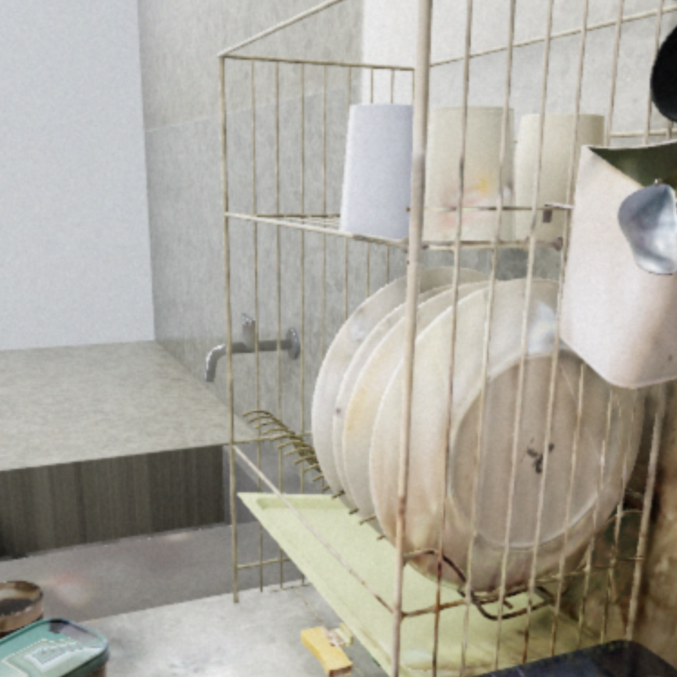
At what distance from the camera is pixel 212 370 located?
1.294 meters

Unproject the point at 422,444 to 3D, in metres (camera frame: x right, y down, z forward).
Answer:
(0.055, 0.070, 0.533)

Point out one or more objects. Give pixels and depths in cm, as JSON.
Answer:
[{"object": "wire dish rack", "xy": [326, 647], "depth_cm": 61.0}, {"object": "steel serving spoon", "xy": [645, 221], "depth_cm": 41.6}]

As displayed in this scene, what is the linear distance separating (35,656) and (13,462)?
0.768 meters

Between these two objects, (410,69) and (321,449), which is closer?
(321,449)

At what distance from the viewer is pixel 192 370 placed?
6.747ft

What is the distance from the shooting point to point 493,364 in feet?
1.762

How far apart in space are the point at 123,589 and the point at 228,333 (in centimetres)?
35.9

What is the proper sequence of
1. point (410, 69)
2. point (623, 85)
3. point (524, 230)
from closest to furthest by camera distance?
point (524, 230) < point (623, 85) < point (410, 69)

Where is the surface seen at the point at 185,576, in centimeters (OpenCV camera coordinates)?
(-19.5, 30.2, 101.0)

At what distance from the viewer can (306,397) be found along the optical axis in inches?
51.73

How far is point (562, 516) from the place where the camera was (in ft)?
1.917

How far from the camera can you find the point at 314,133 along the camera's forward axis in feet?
3.973

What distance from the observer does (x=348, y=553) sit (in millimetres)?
813

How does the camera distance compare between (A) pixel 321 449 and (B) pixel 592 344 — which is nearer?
(B) pixel 592 344

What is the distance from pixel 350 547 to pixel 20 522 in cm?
81.3

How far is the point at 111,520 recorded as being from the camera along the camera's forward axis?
1465 millimetres

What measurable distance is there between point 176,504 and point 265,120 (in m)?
0.708
